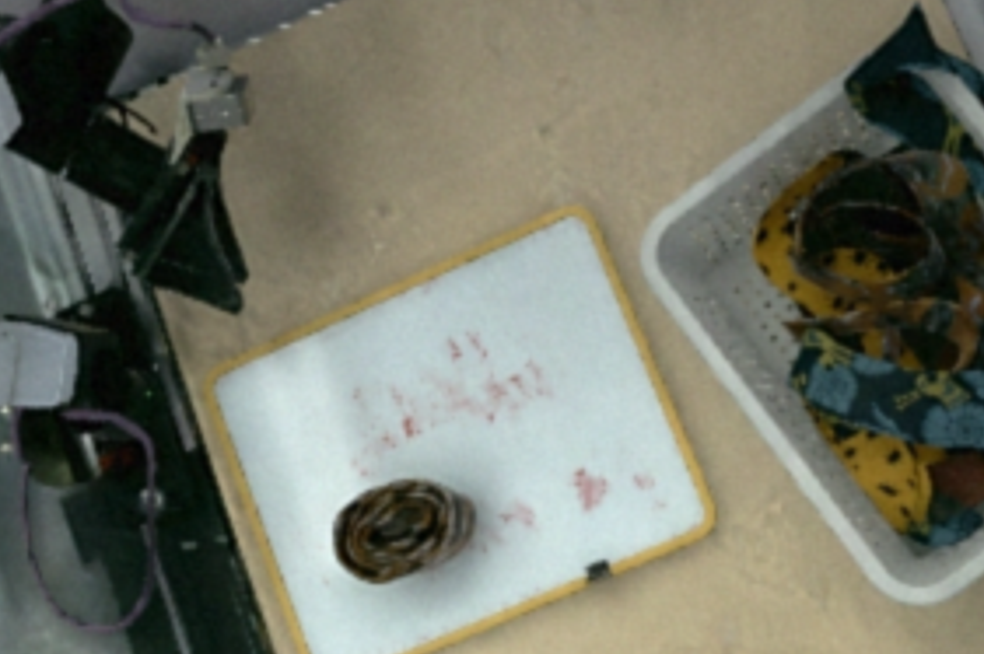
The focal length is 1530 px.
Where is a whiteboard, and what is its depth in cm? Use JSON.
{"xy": [390, 375], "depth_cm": 125.5}
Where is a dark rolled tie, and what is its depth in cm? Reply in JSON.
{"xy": [442, 508], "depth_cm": 115.9}
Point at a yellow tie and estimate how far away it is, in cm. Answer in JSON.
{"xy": [901, 484], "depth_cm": 111.5}
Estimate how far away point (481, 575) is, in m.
1.23
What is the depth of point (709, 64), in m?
1.24
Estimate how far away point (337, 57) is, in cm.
129.7
